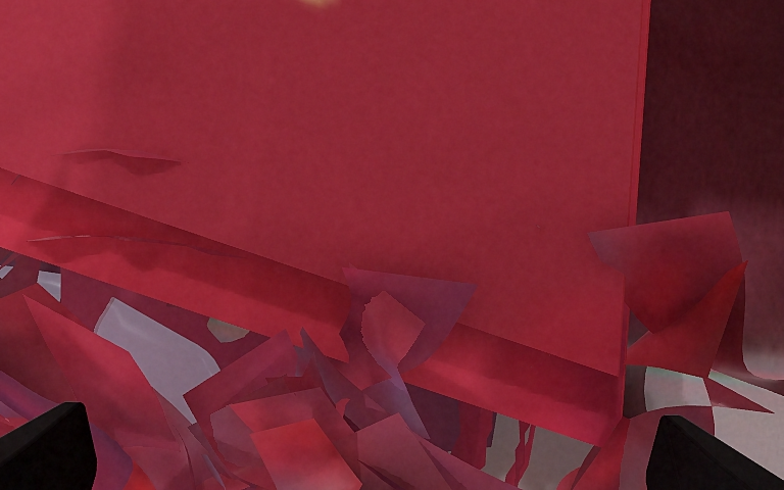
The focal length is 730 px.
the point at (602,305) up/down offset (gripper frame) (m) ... 0.015 up
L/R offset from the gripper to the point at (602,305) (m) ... 0.038 to the right
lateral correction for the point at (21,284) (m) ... 0.079 to the left
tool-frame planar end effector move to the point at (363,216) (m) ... 0.002 to the left, 0.029 up
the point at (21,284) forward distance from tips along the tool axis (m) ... 0.050
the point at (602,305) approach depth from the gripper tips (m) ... 0.015
